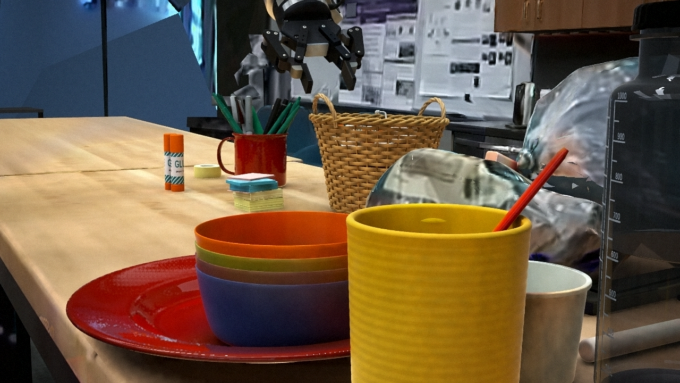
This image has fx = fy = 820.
[INFO] 3D dist the green bowl at pixel column 259, row 264 to the wicker basket at pixel column 324, row 132: 55.6 cm
[INFO] sensor-to-orange bowl at pixel column 283, row 236 distance: 57.3 cm
[INFO] depth difference (the point at column 246, row 127 farther than the green bowl at pixel column 259, row 264): 80.0 cm
[INFO] more distant: the red plate at pixel column 161, row 319 or the wicker basket at pixel column 324, row 132: The wicker basket
[INFO] the point at column 215, row 234 distance from viewpoint: 54.2 cm
[INFO] the point at column 238, row 121 depth from viewpoint: 125.9 cm
